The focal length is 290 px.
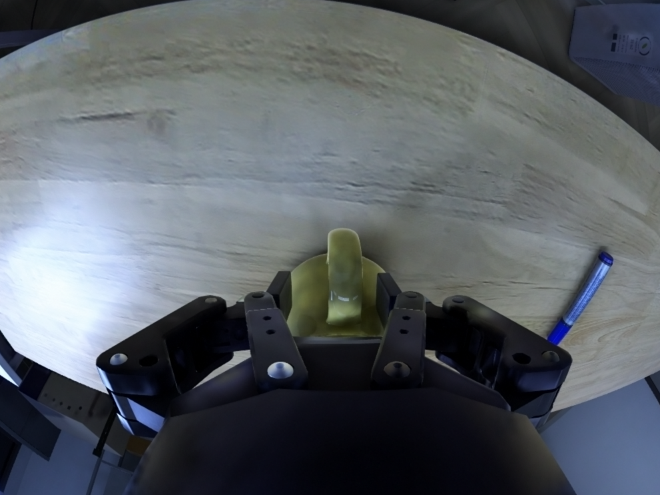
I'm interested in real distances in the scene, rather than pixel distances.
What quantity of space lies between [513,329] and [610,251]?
10.63 inches

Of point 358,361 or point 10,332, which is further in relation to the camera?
point 10,332

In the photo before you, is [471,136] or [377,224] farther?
[377,224]

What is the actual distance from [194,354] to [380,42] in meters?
0.18

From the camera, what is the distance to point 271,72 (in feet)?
0.47

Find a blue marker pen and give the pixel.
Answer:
(579, 301)

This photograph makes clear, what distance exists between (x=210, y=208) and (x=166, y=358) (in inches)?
5.46

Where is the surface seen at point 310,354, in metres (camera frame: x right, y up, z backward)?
(-0.005, -0.030, -0.079)

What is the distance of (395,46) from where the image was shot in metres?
0.14

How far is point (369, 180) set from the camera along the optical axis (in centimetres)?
18.0

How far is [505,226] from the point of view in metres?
0.20

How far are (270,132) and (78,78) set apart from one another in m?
0.15

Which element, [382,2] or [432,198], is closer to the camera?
[432,198]

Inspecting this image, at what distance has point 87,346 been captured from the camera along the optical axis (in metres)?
0.29

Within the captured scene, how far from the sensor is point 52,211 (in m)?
0.18

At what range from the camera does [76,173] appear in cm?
16.7

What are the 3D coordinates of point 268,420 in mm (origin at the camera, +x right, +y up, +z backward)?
(-6, -16, -24)

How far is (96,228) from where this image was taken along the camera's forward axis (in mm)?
194
